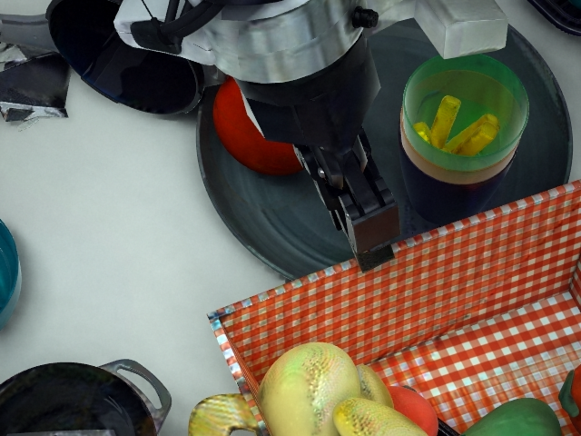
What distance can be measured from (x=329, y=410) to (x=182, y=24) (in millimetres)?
250

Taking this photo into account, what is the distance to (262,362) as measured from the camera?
42.11 inches

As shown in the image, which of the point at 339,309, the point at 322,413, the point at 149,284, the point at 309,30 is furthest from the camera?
the point at 149,284

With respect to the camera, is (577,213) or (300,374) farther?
(577,213)

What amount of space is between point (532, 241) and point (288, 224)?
16.9 centimetres

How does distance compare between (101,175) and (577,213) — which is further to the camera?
(101,175)

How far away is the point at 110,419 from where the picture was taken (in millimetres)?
1006

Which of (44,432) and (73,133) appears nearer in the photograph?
(44,432)

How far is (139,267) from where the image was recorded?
3.781 feet

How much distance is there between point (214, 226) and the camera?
3.831 feet

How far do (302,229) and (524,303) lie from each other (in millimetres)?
154

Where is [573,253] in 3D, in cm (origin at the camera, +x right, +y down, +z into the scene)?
(18.1, 2.3, 111.3)

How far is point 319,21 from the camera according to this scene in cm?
85.5

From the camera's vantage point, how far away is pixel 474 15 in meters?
0.875

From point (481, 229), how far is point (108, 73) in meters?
0.308

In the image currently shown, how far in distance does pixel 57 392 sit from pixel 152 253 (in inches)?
6.64

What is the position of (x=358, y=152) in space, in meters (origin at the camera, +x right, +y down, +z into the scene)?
(0.036, -0.035, 0.930)

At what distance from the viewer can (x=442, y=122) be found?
111.5 cm

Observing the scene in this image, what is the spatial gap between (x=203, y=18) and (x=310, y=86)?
0.243 feet

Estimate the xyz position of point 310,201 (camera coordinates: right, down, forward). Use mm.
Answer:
(13, -11, 1170)

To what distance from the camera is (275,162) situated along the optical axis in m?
1.140

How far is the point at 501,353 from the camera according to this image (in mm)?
1118

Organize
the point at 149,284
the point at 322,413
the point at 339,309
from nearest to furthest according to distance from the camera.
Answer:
the point at 322,413 → the point at 339,309 → the point at 149,284
